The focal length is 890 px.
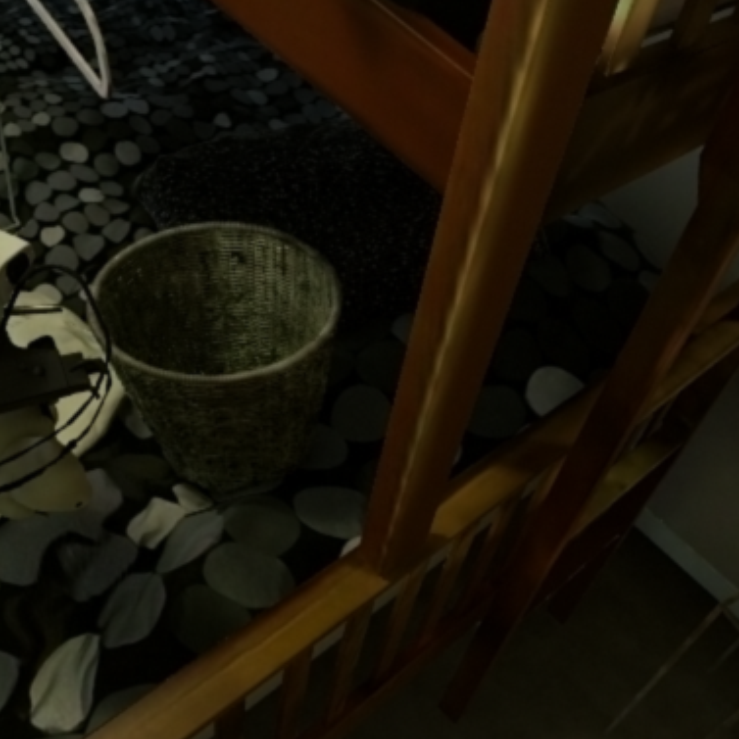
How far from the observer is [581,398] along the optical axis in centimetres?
125.2

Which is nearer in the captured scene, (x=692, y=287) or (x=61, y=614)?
(x=692, y=287)

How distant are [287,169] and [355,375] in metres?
0.359

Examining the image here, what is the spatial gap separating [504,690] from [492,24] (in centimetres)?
162.3

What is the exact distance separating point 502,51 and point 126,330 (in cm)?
73.0

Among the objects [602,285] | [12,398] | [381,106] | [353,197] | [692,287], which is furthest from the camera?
[602,285]

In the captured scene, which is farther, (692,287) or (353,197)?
(353,197)

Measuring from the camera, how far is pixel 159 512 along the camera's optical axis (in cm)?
118.2

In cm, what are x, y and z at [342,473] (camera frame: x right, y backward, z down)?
(-3.6, -124.7, 14.7)

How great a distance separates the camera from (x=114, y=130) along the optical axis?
170.0cm

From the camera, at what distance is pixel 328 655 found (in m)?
1.901

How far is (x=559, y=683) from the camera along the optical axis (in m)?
1.916

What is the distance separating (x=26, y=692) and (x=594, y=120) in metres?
0.831

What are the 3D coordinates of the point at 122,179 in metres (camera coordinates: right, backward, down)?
(-0.404, -1.657, -0.308)

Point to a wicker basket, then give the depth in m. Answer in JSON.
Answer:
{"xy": [253, 424], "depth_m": 1.080}

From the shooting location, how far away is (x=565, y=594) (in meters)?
1.956

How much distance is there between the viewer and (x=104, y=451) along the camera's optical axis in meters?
1.237

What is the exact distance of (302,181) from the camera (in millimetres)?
1488
